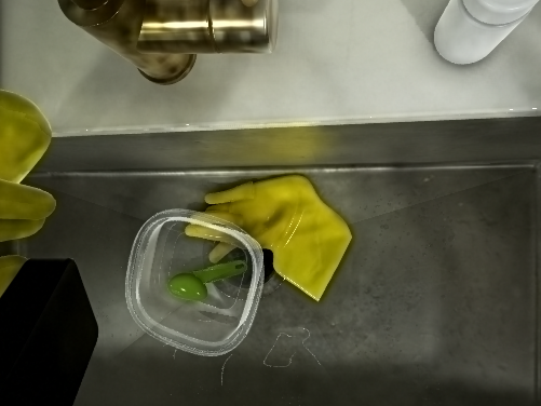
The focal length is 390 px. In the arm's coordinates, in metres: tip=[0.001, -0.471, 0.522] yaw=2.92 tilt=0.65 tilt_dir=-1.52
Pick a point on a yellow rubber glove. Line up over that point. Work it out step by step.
Yellow rubber glove: at (270, 215)
Spot straight below the gripper: (332, 211)
Gap right in the image: about -0.079 m
Gap up in the image: about -0.005 m
Image right, in the arm's axes = (cos(yaw), sin(yaw)) = (cos(2.92), sin(2.92)) = (-0.976, 0.220)
Image up, in the arm's axes = (-sin(yaw), cos(yaw)) = (-0.220, -0.976)
Move = gap right * image right + gap up * image up = -0.079 * (-0.976, 0.220) + (-0.005) * (-0.220, -0.976) = (0.078, -0.013) m
New position = tip + move = (0.001, -0.471) + (0.078, -0.013) = (0.079, -0.484) m
Distance to move = sqrt(0.078^2 + (-0.013)^2) = 0.079 m
Already lined up (within 0.02 m)? 0.079 >= 0.02, so no
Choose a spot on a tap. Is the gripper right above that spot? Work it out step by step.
Tap: at (183, 30)
Spot straight below the gripper: (332, 211)
Gap right in the image: about -0.079 m
Gap up in the image: about 0.104 m
Image right, in the arm's axes = (cos(yaw), sin(yaw)) = (cos(2.92), sin(2.92)) = (-0.976, 0.220)
Image up, in the arm's axes = (-sin(yaw), cos(yaw)) = (-0.220, -0.976)
Move = gap right * image right + gap up * image up = -0.079 * (-0.976, 0.220) + 0.104 * (-0.220, -0.976) = (0.054, -0.119) m
New position = tip + move = (0.001, -0.471) + (0.054, -0.119) = (0.055, -0.590) m
Distance to move = sqrt(0.054^2 + (-0.119)^2) = 0.131 m
Lined up (within 0.02 m)? 0.131 >= 0.02, so no
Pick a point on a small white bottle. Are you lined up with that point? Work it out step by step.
Small white bottle: at (476, 5)
Spot straight below the gripper: (332, 211)
Gap right in the image: about 0.071 m
Gap up in the image: about 0.104 m
Image right, in the arm's axes = (cos(yaw), sin(yaw)) = (cos(2.92), sin(2.92)) = (-0.976, 0.220)
Image up, in the arm's axes = (-sin(yaw), cos(yaw)) = (-0.220, -0.976)
Move = gap right * image right + gap up * image up = 0.071 * (-0.976, 0.220) + 0.104 * (-0.220, -0.976) = (-0.092, -0.086) m
New position = tip + move = (0.001, -0.471) + (-0.092, -0.086) = (-0.091, -0.557) m
Distance to move = sqrt((-0.092)^2 + (-0.086)^2) = 0.126 m
Lined up (within 0.02 m)? 0.126 >= 0.02, so no
